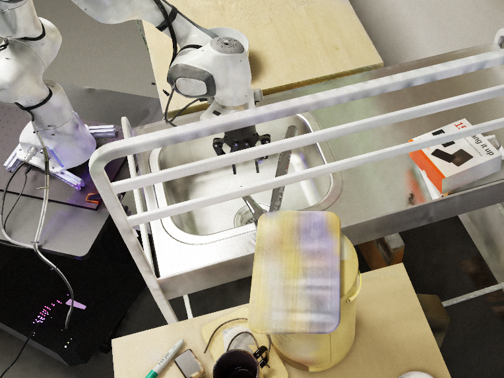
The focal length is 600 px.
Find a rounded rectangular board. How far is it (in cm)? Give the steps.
Pixel: (310, 249)
Endpoints: (252, 272), (340, 273)
Apparent size = √((340 - 252)² + (273 - 272)²) = 88 px
Real size ≈ 14.9 cm
Depth = focal length × real size / apparent size = 600 × 14.9 / 88 = 101.6 cm
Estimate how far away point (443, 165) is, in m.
1.42
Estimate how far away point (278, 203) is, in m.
1.40
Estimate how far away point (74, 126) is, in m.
1.65
